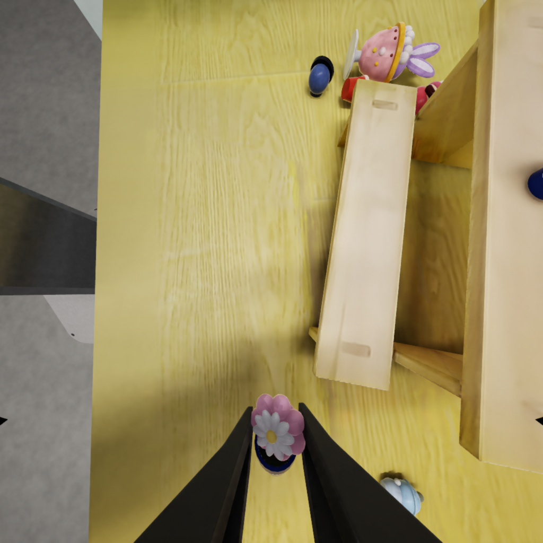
The distance from the camera to the blue black figurine at (322, 62) is 20 cm.
Judging by eye, the point at (80, 277) is 25 cm from the camera.
From the viewpoint of this photo, the point at (471, 448) is 8 cm away.
